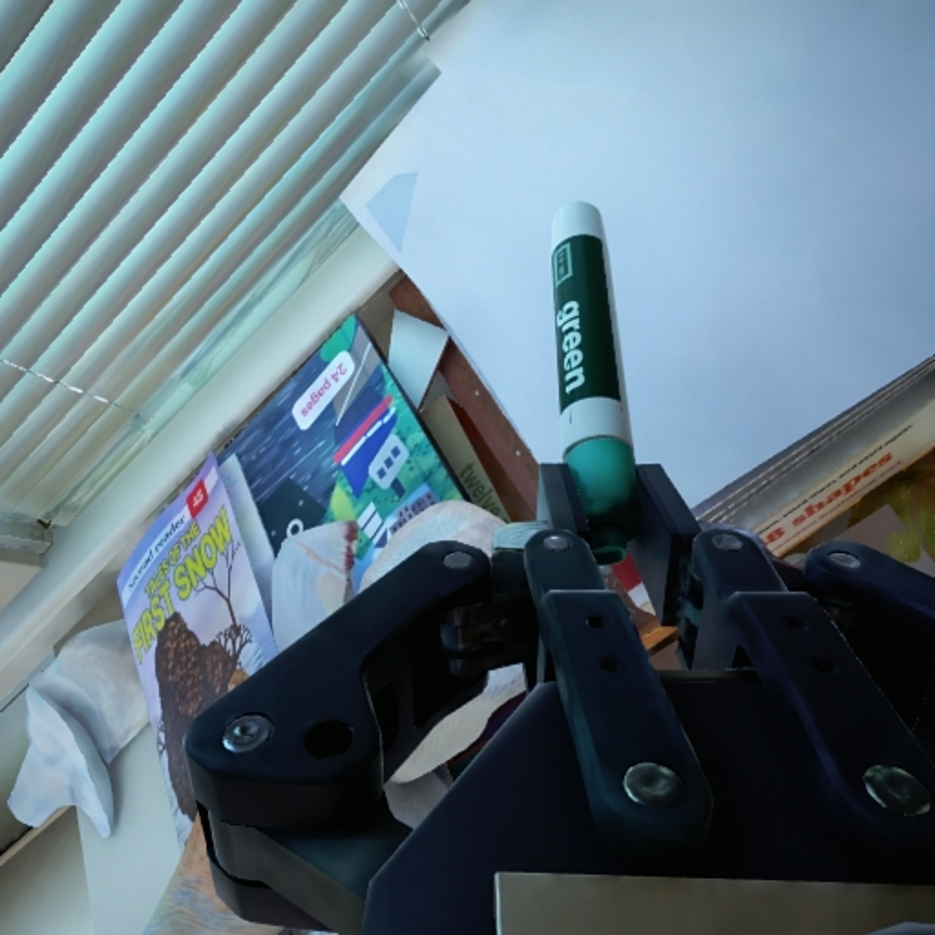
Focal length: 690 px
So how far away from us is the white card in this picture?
0.413 m
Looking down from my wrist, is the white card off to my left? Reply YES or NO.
YES
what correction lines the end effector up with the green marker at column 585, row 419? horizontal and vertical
0.003 m left / 0.019 m up
